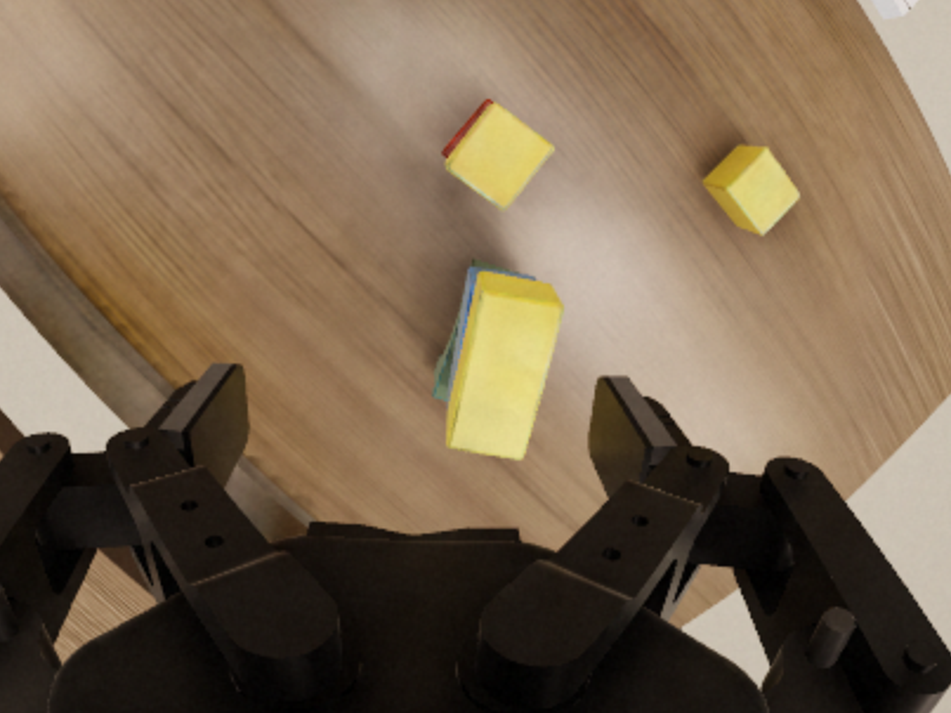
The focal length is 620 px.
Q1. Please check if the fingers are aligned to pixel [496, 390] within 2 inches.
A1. yes

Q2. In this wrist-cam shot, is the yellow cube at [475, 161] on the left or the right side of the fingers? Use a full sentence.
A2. The lateral correction needed for the yellow cube at [475, 161] is to the right.

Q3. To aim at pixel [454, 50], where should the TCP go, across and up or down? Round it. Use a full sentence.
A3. Along its own axes, the gripper should go toward pixel [454, 50] by 1 inch right and 4 inches up.

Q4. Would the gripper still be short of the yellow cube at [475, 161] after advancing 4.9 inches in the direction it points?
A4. no

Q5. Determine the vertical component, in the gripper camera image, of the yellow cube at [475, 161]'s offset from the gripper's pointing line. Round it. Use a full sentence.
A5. In the eye-in-hand camera, the up/down gap between the gripper's aim and the yellow cube at [475, 161] is 2 inches up.

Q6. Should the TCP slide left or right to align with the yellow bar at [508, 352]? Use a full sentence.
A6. The lateral correction needed for the yellow bar at [508, 352] is to the right.

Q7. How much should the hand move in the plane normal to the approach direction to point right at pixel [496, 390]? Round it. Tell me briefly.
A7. Move 1 inch right and 1 inch down.

